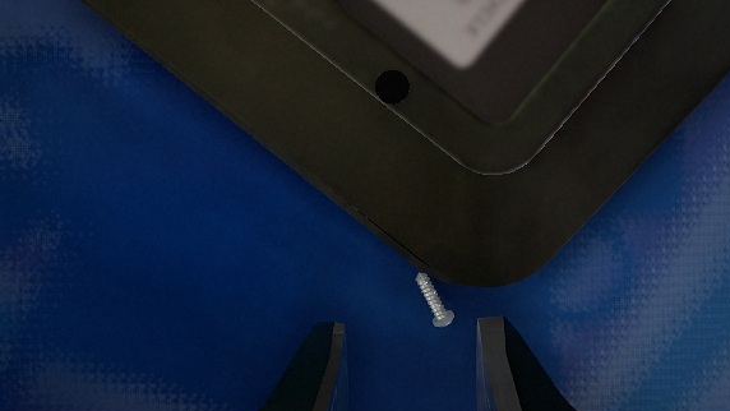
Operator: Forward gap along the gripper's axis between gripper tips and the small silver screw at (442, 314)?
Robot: 1.2 cm
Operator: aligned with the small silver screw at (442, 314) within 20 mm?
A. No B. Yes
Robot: B
